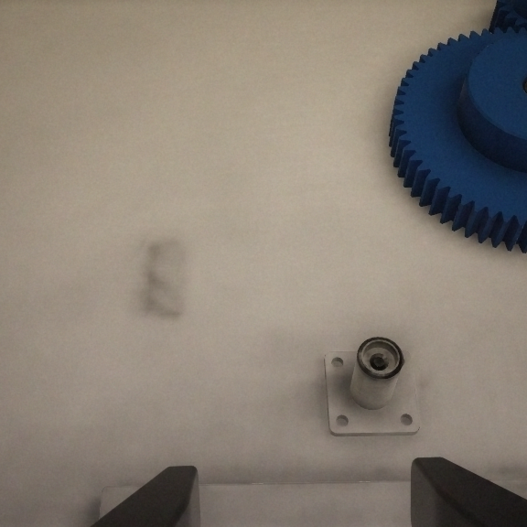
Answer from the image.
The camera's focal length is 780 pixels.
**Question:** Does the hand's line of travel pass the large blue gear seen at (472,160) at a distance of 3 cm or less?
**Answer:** no

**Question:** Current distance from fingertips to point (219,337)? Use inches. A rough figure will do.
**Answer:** 2 in

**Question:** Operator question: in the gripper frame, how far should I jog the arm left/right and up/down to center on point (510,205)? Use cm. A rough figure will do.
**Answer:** right 5 cm; up 3 cm

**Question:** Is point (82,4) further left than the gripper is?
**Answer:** yes

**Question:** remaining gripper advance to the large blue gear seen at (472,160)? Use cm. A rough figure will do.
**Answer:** 8 cm

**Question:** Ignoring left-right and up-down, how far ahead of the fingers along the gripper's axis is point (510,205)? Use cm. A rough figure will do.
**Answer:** 7 cm

